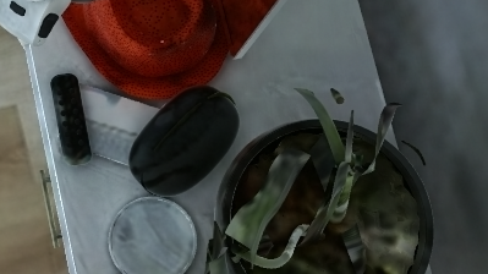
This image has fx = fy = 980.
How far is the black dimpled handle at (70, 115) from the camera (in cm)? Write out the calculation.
Actual span ≈ 12.3 cm
Edges: (63, 73), (79, 164)
Span in the image = √((79 - 63)² + (164 - 73)²) = 92 px
Depth = focal length · actual span / span in the image = 980 · 12.3 / 92 = 131.0 cm
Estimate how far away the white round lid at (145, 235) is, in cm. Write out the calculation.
Actual span ≈ 11.4 cm
Edges: (109, 235), (196, 235)
Span in the image = 196 - 109 = 87 px
Depth = focal length · actual span / span in the image = 980 · 11.4 / 87 = 128.4 cm
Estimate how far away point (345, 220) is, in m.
1.05
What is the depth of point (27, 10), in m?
1.01
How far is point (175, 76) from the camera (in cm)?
130.6
